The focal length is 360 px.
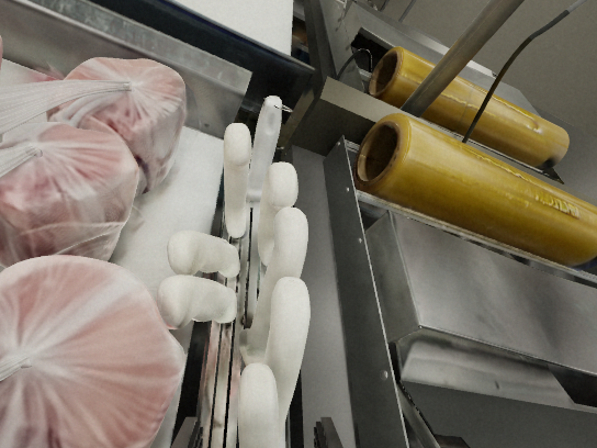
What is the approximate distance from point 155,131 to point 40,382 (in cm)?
22.7

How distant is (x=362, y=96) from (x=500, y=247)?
27.2 cm

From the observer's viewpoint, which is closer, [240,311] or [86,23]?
[240,311]

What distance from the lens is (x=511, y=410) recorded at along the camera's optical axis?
307 mm

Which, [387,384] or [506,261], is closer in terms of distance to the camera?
[387,384]

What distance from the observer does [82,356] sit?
163 mm

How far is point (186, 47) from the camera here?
398 millimetres

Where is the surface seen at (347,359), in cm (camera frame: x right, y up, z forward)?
(4.4, -12.7, 34.3)

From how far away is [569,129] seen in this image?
4.455 feet

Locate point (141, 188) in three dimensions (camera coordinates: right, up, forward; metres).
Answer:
(-0.162, 0.037, 0.350)

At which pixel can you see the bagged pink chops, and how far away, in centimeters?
(91, 413), 15.9 centimeters

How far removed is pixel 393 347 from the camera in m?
0.368

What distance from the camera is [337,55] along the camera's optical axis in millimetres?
721

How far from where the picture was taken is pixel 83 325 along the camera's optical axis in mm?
170

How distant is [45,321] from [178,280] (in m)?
0.073

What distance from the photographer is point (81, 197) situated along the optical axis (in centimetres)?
23.3

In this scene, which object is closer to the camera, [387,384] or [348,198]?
[387,384]

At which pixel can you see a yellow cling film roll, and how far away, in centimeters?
(459, 170), 41.6 centimeters

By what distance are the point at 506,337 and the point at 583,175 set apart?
3.328ft
